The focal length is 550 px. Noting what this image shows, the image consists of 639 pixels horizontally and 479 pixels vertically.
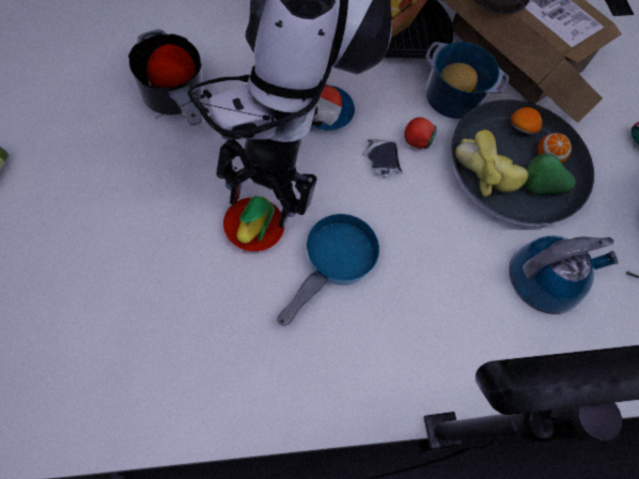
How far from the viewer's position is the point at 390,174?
0.941m

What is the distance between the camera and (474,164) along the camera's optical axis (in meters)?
0.920

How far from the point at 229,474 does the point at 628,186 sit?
1.140 meters

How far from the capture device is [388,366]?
2.638ft

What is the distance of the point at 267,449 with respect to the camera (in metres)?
0.738

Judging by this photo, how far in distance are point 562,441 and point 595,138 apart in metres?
0.928

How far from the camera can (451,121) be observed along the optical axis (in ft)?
3.309

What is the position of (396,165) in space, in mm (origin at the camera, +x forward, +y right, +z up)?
(943, 133, 127)

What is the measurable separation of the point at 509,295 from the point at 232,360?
0.443m

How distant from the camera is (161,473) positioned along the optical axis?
1.401 metres

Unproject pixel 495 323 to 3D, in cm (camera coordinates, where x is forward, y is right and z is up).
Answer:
(85.0, 27.2, -13.0)

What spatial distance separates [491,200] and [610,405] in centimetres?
56.0

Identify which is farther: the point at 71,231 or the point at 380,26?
the point at 71,231

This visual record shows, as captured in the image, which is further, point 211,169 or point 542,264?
point 211,169

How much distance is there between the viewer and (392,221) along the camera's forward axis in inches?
35.71

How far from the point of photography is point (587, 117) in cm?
104.6

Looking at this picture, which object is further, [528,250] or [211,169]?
[211,169]
